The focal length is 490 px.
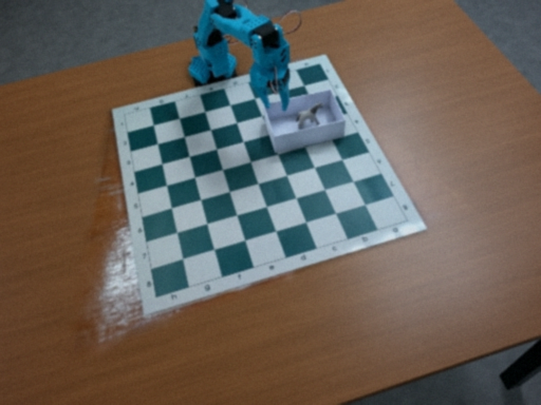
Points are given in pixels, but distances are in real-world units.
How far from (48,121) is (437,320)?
0.900 metres

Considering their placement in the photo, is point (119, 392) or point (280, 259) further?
point (280, 259)

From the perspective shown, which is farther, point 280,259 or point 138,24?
point 138,24

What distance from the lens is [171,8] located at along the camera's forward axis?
2.566 m

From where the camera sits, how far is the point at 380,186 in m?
0.914

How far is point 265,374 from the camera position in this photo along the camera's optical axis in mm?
734

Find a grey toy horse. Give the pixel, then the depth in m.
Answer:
(312, 111), 0.975 m

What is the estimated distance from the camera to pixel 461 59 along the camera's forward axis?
1.100 meters

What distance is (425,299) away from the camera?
0.784m

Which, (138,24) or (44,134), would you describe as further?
(138,24)

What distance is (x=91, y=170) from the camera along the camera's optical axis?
992 mm

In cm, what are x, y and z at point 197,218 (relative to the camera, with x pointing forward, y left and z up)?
(90.2, 13.6, -3.0)

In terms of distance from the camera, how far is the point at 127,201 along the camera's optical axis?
0.936 m

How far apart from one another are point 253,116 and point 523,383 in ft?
3.489

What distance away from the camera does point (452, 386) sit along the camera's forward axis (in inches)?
55.05

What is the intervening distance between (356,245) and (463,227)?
19.2 cm

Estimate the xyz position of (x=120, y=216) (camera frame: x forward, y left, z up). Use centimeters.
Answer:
(92.0, 28.3, -2.7)

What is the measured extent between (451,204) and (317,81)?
41.0 centimetres
